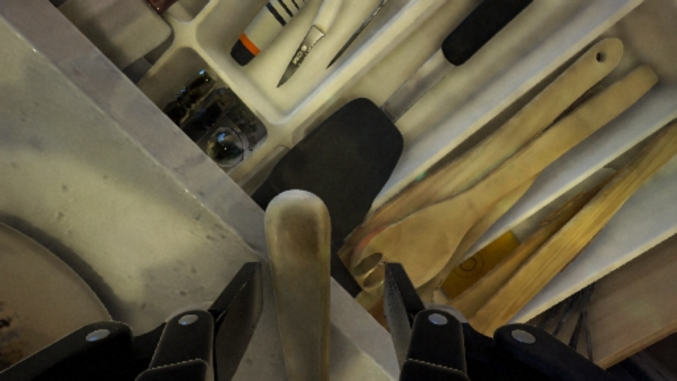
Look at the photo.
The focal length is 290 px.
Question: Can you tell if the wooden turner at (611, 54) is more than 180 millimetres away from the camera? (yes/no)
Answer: Yes

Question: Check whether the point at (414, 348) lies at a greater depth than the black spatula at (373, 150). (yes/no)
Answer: No

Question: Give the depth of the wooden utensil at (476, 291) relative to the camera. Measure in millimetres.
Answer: 269 millimetres

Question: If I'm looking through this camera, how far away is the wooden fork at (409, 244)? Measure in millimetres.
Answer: 243 millimetres

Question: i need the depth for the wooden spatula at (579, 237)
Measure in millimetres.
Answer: 264 millimetres

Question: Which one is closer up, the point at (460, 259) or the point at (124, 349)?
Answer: The point at (124, 349)

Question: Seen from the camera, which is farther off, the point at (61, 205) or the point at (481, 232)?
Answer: The point at (481, 232)

